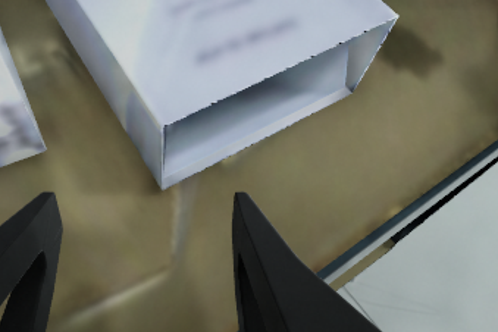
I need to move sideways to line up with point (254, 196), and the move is 0.040 meters to the right.
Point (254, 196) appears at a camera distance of 0.196 meters.
